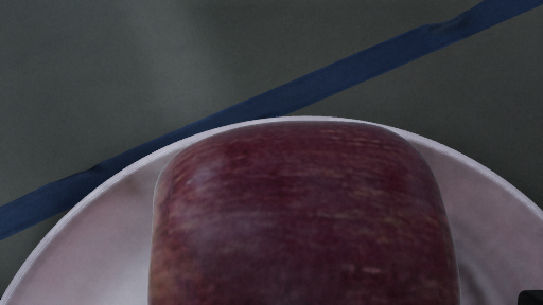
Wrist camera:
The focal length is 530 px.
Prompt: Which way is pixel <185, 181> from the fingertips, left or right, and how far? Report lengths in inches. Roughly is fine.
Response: left by 1

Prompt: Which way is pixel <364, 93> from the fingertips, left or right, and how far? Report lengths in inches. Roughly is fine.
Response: right by 1

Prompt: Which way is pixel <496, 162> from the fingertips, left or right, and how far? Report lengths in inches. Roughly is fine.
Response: right by 3

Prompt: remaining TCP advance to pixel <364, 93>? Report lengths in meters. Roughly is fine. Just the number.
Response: 0.09

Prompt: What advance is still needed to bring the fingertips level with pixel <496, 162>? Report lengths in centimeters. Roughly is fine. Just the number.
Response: 8

